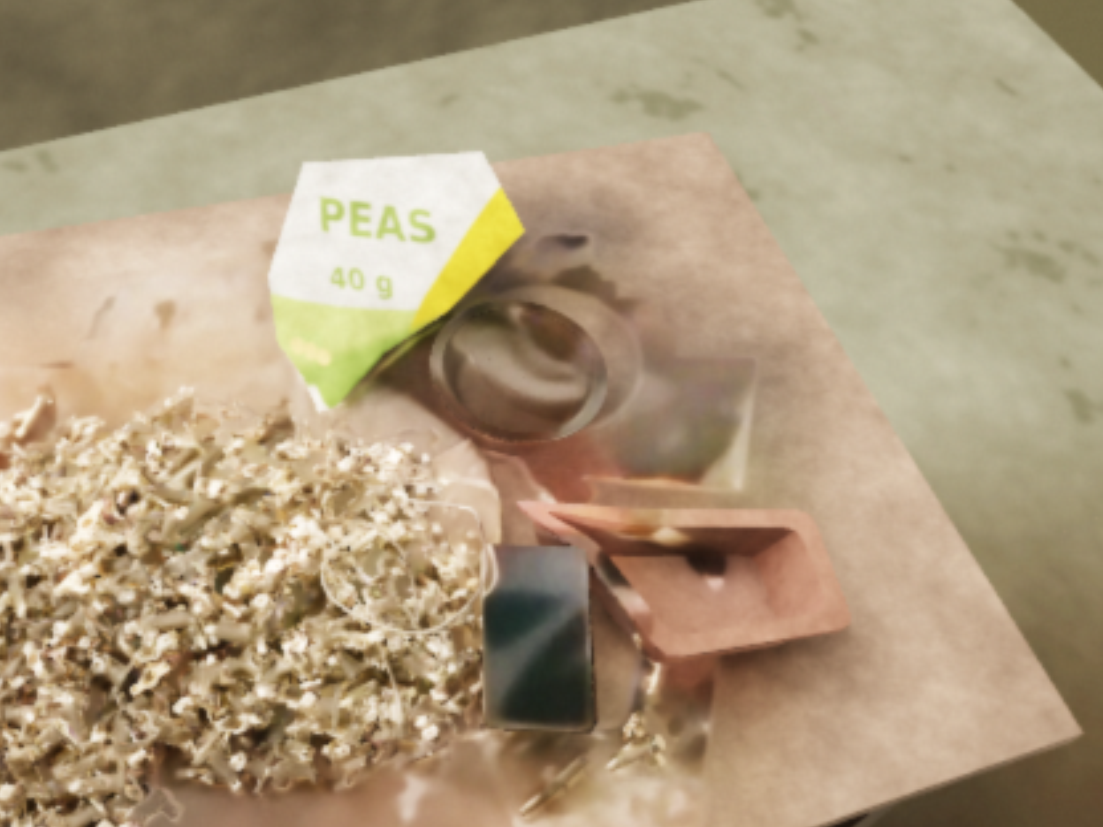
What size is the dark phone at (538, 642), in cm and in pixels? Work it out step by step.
Real size: about 14.9 cm
Opposite edges: (538, 546), (538, 731)
Size in the image = 731 - 546 = 185 px
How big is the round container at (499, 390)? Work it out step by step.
Real size: about 16.8 cm
Opposite edges: (430, 372), (606, 372)
Size in the image = 606 - 430 = 176 px
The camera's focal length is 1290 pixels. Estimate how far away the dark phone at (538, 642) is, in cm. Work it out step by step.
Depth = focal length * real size / size in the image = 1290 * 14.9 / 185 = 103.9 cm
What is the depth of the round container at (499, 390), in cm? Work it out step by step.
Depth = focal length * real size / size in the image = 1290 * 16.8 / 176 = 123.1 cm
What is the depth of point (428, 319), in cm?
122.0
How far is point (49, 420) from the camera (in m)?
1.17
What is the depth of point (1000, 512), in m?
2.30
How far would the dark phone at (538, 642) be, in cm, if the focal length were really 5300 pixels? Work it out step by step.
Depth = focal length * real size / size in the image = 5300 * 14.9 / 185 = 426.9 cm
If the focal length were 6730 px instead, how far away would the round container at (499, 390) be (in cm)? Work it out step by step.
Depth = focal length * real size / size in the image = 6730 * 16.8 / 176 = 642.4 cm
